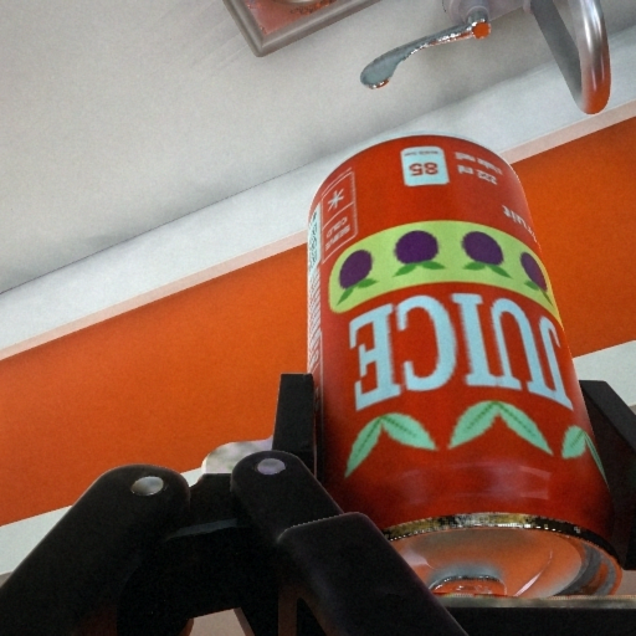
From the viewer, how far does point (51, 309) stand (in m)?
0.84

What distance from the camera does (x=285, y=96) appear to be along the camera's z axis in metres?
0.74

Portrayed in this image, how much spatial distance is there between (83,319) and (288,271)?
24.2cm

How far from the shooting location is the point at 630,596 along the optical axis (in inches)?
3.77

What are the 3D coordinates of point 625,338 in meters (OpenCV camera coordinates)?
(0.203, 0.014, 0.505)

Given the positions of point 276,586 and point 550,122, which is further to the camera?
point 550,122

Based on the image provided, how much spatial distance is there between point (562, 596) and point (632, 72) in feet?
2.13

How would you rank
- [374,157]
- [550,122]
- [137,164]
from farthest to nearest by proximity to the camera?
[137,164], [550,122], [374,157]

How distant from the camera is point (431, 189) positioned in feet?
0.55

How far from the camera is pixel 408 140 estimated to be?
0.585 ft

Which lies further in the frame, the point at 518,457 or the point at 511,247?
the point at 511,247

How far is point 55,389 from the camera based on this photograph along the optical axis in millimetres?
766

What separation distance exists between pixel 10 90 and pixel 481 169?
670mm

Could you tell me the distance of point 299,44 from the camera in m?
0.70

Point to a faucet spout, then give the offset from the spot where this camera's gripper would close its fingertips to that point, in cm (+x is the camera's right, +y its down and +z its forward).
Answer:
(586, 61), offset (13.4, -17.3, 28.5)

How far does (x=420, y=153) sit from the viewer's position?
0.17 meters

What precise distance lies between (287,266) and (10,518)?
1.094 feet

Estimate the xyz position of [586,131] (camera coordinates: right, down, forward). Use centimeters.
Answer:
(22.7, -15.8, 64.7)

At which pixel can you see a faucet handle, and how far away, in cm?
(374, 75), 61.5 cm
